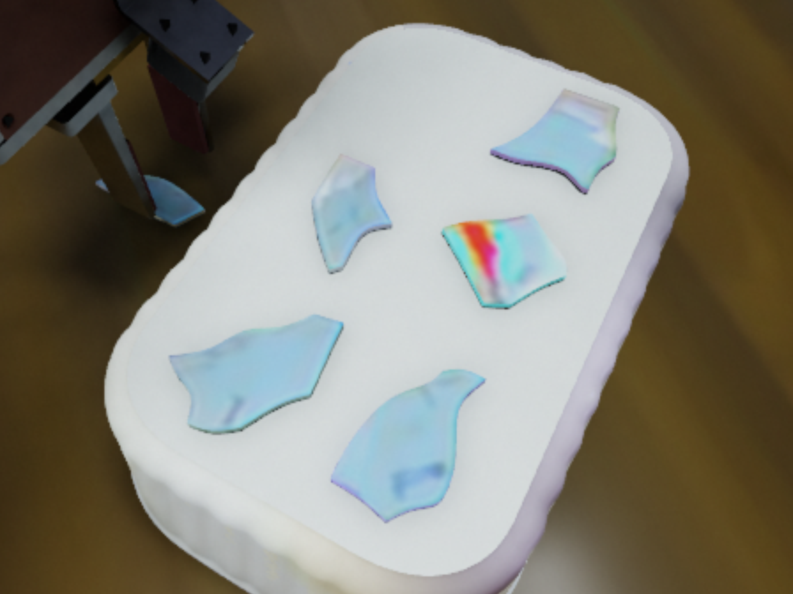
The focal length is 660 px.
Q: how wide the white storage bin at (439, 133) is?
A: 14.4 cm.
Q: Give an estimate of the overall length of the white storage bin at (439, 133).
A: 23.5 cm.
